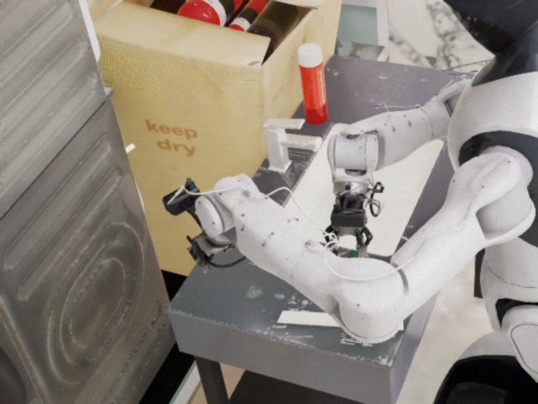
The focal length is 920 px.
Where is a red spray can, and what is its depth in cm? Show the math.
Pixel: (318, 105)
Endpoints: (302, 93), (325, 91)
Apparent size = √((325 - 302)² + (93 - 91)²) = 23 px
Physical size ≈ 5.8 cm
Distance from the camera = focal length · physical size / apparent size = 920 · 5.8 / 23 = 232.0 cm
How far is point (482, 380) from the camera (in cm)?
246.8
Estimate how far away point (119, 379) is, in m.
2.375
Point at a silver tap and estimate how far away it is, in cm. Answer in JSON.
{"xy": [283, 140], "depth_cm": 222.4}
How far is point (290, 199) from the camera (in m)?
2.217
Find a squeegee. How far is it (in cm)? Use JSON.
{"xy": [304, 321], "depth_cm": 190.8}
